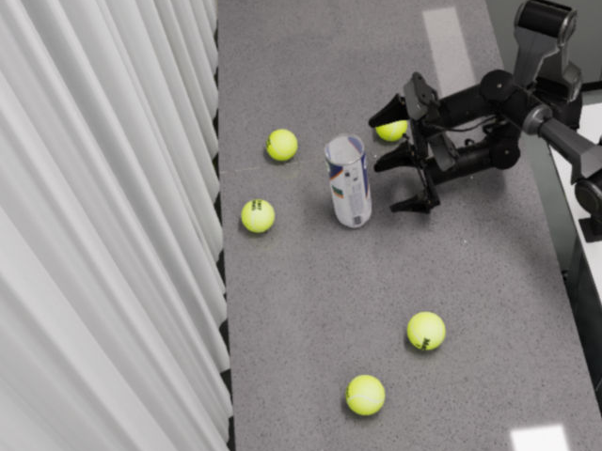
From the lens, the tennis ball can at (345, 191) is about 1.5 metres away.
How much farther the yellow tennis ball at (285, 142) is than the spot at (110, 158) from the camera: 0.7 metres.
The camera is separated from the spot at (529, 53) by 1.5 metres.
Between the spot at (576, 191) and the spot at (593, 85), the lens is nearest to the spot at (576, 191).
